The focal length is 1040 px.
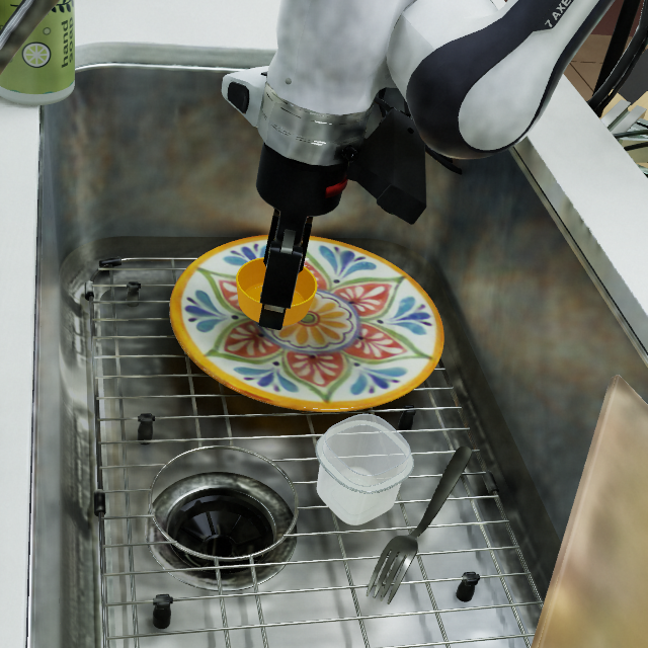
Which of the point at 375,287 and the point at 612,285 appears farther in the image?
the point at 375,287

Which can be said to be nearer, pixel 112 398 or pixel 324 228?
pixel 112 398

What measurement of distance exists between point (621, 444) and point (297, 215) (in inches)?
25.00

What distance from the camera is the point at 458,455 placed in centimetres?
89.6

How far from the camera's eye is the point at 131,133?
1000 mm

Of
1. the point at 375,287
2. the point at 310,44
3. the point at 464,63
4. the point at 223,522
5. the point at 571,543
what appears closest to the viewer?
the point at 571,543

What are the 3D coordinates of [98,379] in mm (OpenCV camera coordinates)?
(-205, 50, 944)

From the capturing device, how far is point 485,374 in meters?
0.97

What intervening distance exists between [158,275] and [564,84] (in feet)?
1.48

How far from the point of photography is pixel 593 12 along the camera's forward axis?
72.0 cm

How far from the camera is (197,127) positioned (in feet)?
3.31

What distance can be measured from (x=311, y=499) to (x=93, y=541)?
0.609 ft

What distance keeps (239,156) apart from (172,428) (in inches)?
11.44

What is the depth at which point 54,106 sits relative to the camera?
92.8cm

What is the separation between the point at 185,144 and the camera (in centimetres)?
101.8

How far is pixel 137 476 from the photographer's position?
86.7 centimetres

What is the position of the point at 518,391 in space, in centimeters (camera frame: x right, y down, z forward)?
(17.0, 5.9, 90.6)
